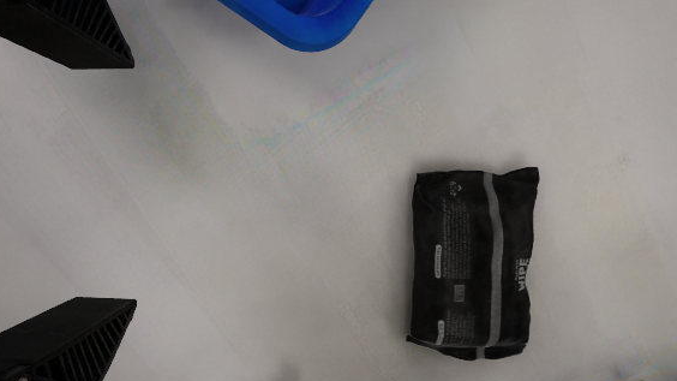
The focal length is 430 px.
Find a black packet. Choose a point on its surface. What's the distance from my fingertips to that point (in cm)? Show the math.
Where the fingertips would meet: at (127, 185), depth: about 18.9 cm
Black packet: at (478, 259), depth: about 28.7 cm
Forward = object depth - fingertip depth = 28.7 - 18.9 = 9.8 cm
Right of the fingertips: about 19.7 cm
Down from the fingertips: about 4.2 cm
Distance = sqrt(forward^2 + right^2 + down^2) = sqrt(9.8^2 + 19.7^2 + 4.2^2) = 22.4 cm
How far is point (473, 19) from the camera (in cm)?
29.6
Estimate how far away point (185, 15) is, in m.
0.269
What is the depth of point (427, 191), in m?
0.295
